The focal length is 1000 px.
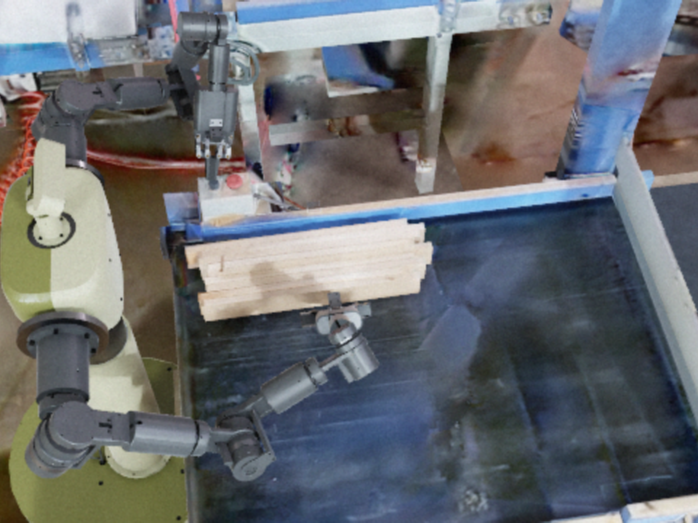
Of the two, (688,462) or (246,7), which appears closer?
(688,462)

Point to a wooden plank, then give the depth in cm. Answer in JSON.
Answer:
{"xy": [242, 289], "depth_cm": 228.9}

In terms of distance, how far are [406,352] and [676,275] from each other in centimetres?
62.0

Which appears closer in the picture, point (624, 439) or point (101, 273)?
point (101, 273)

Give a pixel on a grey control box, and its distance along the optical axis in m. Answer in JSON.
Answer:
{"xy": [229, 212], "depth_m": 2.407}

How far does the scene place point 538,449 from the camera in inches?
84.52

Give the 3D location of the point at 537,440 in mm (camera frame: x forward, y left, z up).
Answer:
(2158, -407, -388)

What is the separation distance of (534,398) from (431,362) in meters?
0.24

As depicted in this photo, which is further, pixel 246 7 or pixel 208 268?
pixel 246 7

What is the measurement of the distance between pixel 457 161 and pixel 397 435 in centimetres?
180.2

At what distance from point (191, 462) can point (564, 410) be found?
2.689 ft

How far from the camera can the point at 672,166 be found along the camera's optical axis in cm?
376.9

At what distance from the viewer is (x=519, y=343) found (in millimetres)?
2291

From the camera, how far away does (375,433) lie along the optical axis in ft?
7.10

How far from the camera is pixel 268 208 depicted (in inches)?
95.64

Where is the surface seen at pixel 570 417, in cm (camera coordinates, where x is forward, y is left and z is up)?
(218.9, -48.6, -34.3)

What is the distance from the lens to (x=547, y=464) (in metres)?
2.13

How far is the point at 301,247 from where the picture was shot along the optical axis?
2354 millimetres

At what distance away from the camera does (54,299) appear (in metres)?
1.84

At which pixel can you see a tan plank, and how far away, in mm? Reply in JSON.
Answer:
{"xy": [365, 291], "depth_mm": 2321}
